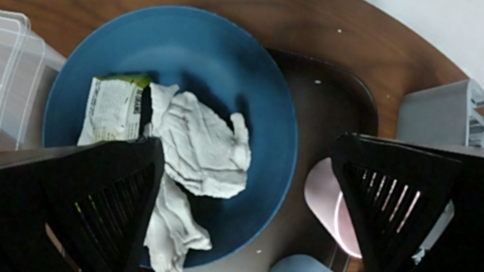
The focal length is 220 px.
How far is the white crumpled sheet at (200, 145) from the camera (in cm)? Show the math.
True size ≈ 7.1 cm
Opposite edges: (200, 102), (200, 194)
Size in pixels = 194 − 102 = 92 px
Depth = focal length × true size / size in pixels = 220 × 7.1 / 92 = 17.0 cm
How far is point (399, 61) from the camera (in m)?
0.231
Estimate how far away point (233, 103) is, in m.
0.195
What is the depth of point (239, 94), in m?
0.195
